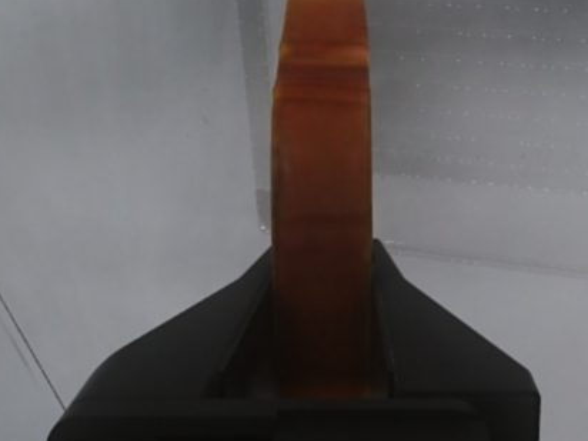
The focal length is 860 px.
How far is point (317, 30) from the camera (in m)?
0.192
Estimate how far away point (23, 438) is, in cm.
51.9
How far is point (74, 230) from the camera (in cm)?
43.5
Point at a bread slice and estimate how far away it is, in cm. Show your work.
Position in the image: (308, 69)
Opposite edges: (271, 161), (372, 161)
Span in pixels = 372 - 271 = 101 px
Real span ≈ 2.0 cm
Distance = focal length × real span / span in pixels = 860 × 2.0 / 101 = 17.0 cm
